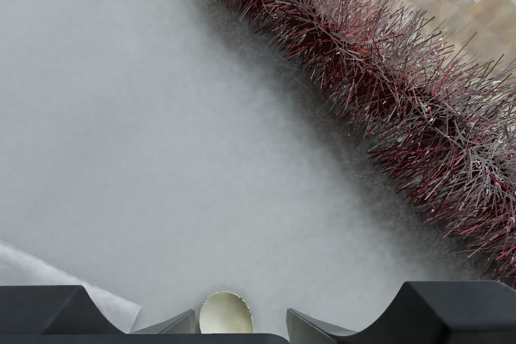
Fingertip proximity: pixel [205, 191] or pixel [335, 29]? Pixel [205, 191], it's closer.
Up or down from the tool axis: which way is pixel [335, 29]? You'd move up.
